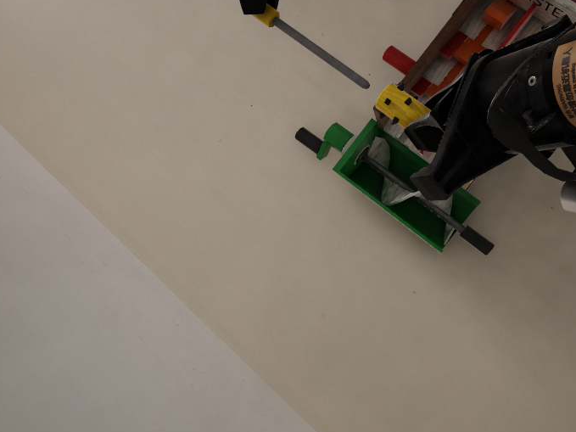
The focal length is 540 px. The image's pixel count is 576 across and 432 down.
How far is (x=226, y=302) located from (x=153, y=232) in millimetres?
128

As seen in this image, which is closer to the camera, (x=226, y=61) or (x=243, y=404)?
(x=243, y=404)

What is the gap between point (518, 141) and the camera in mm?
267

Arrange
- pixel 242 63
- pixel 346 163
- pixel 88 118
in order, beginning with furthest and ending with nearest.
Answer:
pixel 88 118
pixel 242 63
pixel 346 163

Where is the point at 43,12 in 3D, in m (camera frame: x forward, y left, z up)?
(0.735, 0.330, 0.275)

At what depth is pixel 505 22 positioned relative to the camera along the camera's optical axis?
502 mm

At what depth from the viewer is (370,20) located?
2.062 ft

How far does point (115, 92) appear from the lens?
70.0cm

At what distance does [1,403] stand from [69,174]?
1.416ft

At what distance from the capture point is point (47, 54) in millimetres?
728

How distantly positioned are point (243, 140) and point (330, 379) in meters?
0.30

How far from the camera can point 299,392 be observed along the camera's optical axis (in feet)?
2.02

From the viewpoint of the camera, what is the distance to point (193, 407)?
18.52 inches

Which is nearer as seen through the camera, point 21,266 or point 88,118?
point 21,266

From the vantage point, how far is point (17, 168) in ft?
2.13

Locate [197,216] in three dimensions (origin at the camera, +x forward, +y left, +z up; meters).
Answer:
(0.661, 0.110, 0.000)

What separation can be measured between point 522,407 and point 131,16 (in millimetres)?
657

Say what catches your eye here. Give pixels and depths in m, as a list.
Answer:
- auger (379,152): 0.555 m
- axle (269,21): 0.508 m
- brown wall (418,86): 0.519 m
- drum (405,109): 0.415 m
- orange bar (495,19): 0.493 m
- crank (321,149): 0.575 m
